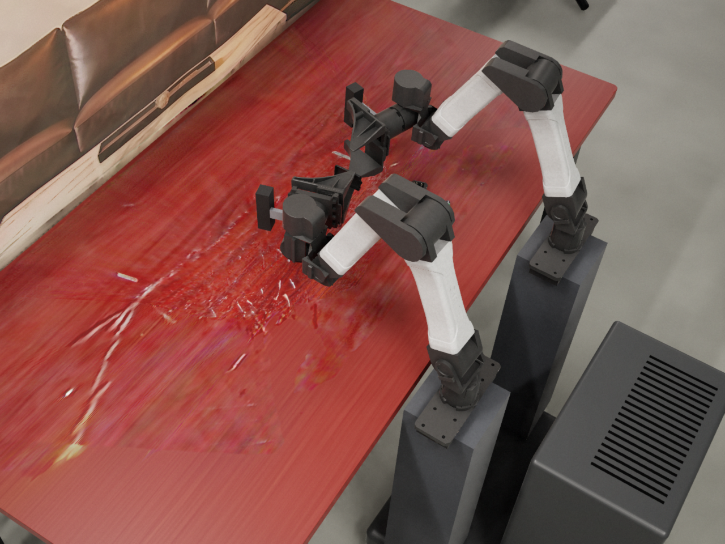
(1) How far into the scene is the point at (x=527, y=457), counting from the camera?
A: 4.3 m
B: 2.2 m
C: 0.6 m
D: 1.2 m
Solution: B: 2.2 m
(2) The point at (x=324, y=47) vs the point at (x=243, y=377): is the first one farther from the camera?
A: Yes
B: No
Solution: A: Yes
(3) Need the farther of the point at (x=595, y=205) and the point at (x=260, y=194) from the camera.
A: the point at (x=595, y=205)
B: the point at (x=260, y=194)
Solution: A: the point at (x=595, y=205)
(4) Depth reading at the point at (x=519, y=116)?
A: 1.4 m
B: 2.2 m
Solution: B: 2.2 m
(5) Please compute the straight-line distance between the point at (x=595, y=205) and the point at (x=527, y=457).
A: 0.3 m
B: 2.1 m
C: 1.1 m
D: 0.6 m
Solution: C: 1.1 m
(6) Please estimate how far the point at (x=519, y=116) lies from the point at (x=240, y=236).
A: 0.7 m
B: 0.2 m
C: 0.4 m
Solution: A: 0.7 m
